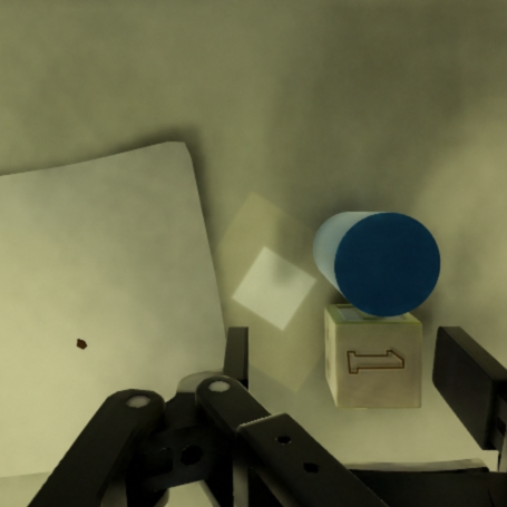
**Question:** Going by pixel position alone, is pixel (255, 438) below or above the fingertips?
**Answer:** below

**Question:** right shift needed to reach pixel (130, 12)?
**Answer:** no

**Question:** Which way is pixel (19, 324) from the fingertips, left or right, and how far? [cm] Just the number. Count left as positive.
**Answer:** 12.4

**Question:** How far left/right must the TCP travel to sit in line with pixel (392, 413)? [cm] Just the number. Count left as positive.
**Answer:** -2.8

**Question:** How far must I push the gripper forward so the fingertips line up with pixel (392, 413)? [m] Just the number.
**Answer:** 0.019

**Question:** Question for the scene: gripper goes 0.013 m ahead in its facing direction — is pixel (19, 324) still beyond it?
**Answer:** yes

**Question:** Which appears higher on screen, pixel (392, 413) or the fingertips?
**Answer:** the fingertips

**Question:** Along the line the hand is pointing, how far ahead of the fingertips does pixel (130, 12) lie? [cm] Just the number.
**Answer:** 4.7

